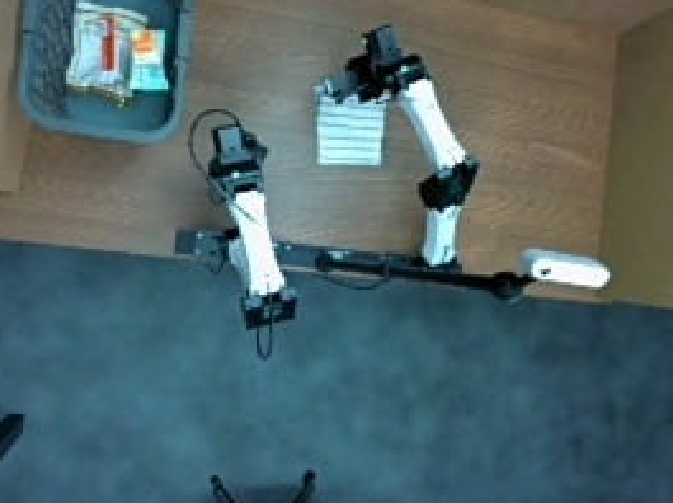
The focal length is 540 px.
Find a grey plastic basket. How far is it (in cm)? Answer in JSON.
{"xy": [161, 115], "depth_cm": 130.2}
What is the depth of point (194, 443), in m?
2.097
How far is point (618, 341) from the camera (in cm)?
252.1
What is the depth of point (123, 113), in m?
1.283
